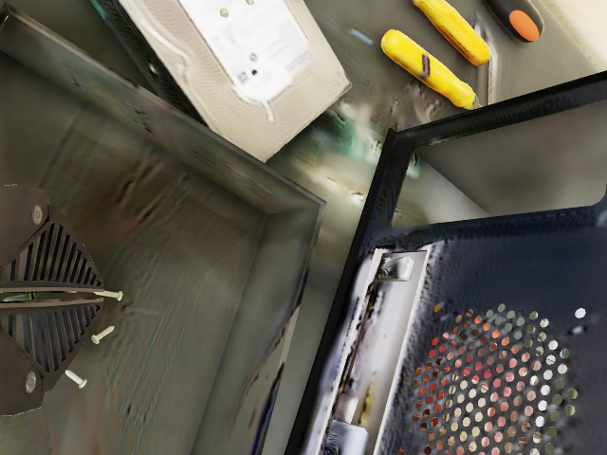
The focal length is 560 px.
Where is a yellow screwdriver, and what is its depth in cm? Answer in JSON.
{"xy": [453, 91], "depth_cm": 40.6}
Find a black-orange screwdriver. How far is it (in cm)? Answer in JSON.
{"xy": [519, 20], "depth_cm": 45.9}
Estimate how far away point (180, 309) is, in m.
0.265
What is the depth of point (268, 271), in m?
0.277
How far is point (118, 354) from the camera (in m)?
0.245
